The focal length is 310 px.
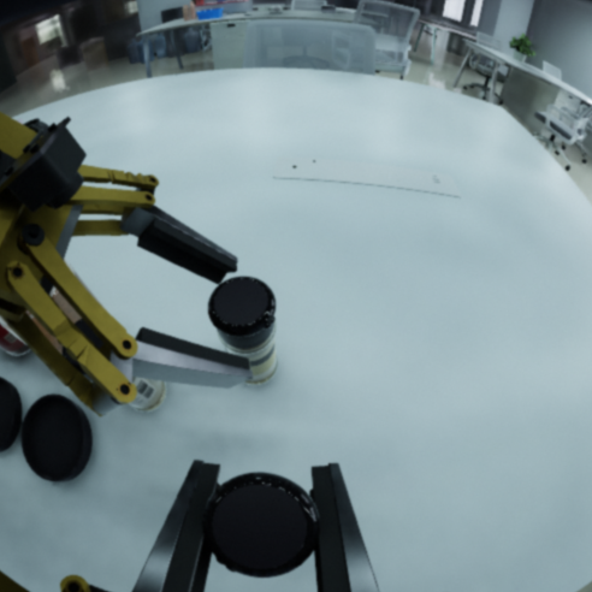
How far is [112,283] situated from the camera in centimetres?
30.9

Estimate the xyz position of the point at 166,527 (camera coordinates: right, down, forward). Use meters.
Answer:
(-0.044, 0.082, 0.079)

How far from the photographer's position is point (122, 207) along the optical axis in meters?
0.169

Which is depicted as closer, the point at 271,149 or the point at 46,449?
the point at 46,449

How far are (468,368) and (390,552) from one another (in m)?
0.187

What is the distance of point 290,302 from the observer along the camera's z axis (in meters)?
0.305

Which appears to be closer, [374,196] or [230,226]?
[230,226]

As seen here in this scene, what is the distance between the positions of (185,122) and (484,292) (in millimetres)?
617

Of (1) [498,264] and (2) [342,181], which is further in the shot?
(2) [342,181]

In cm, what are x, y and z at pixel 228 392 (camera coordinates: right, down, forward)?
(-5.8, 8.4, 25.2)

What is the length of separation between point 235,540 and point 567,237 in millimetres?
626

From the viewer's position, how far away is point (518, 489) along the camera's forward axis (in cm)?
19.7

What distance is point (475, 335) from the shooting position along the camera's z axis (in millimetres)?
289

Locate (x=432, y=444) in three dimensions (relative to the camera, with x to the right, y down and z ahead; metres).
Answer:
(0.120, 0.131, 0.229)

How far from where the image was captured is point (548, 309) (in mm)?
308

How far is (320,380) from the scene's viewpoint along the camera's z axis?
0.262 m

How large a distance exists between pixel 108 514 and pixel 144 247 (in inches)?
8.99

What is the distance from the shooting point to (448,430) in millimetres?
235

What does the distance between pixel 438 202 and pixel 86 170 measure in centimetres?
43.5

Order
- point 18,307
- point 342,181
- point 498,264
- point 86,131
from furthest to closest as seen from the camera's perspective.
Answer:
point 86,131 > point 342,181 > point 498,264 > point 18,307

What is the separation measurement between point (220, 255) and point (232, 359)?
0.240ft

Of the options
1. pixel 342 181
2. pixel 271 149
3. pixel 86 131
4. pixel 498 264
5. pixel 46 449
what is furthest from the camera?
pixel 86 131

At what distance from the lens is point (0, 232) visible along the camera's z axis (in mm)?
70
